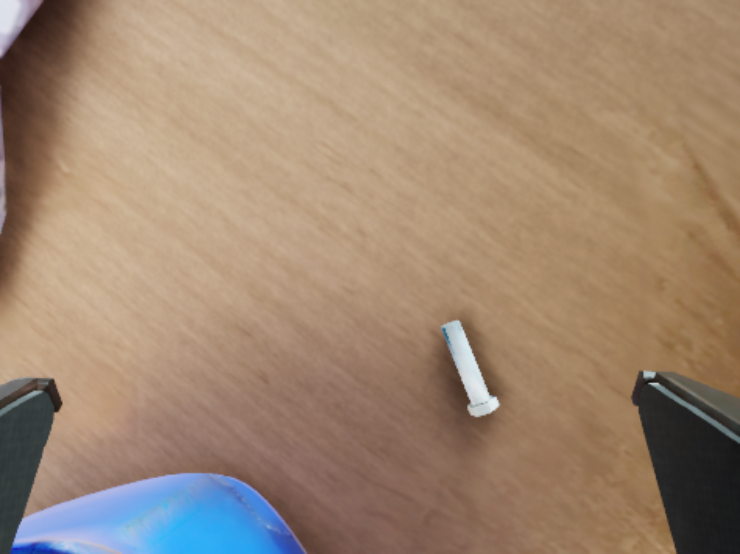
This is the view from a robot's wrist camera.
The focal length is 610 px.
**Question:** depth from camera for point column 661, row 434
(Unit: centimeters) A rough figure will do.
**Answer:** Roughly 8 centimetres

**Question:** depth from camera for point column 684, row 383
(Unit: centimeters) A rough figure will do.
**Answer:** Roughly 8 centimetres

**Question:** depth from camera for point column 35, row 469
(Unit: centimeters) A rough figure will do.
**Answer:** Roughly 8 centimetres

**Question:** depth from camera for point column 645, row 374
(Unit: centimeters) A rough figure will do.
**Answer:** Roughly 8 centimetres

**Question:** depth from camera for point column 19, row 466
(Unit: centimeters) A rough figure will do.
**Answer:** Roughly 8 centimetres

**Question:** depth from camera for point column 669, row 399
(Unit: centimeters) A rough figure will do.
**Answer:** Roughly 8 centimetres

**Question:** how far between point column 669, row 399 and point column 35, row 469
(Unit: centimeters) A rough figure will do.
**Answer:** Roughly 8 centimetres

